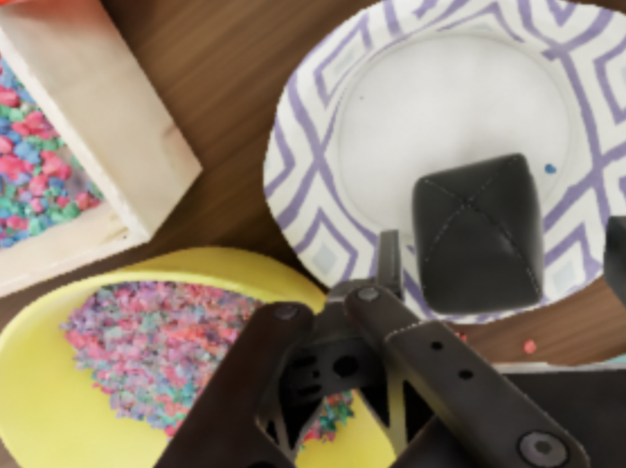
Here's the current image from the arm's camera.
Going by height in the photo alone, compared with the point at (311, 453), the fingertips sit higher.
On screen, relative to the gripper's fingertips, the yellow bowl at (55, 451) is lower.
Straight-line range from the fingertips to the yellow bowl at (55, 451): 23.1 centimeters.
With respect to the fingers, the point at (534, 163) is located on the right.
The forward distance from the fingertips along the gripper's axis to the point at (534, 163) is 6.7 centimeters.
